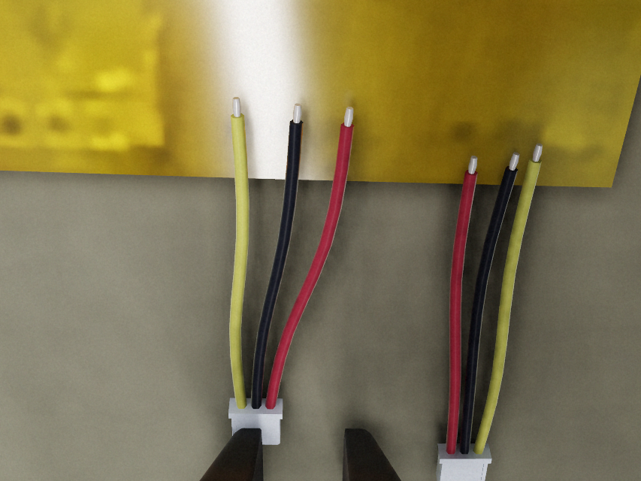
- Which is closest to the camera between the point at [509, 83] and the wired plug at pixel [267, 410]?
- The point at [509, 83]
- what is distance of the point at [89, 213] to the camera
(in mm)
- 98 mm
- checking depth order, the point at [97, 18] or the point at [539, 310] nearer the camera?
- The point at [97, 18]
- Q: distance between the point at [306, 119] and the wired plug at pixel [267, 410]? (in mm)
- 39 mm
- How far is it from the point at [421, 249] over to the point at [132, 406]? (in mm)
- 44 mm
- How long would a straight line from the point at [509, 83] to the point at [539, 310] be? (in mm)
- 31 mm
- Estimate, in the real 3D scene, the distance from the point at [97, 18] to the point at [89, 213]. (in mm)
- 24 mm
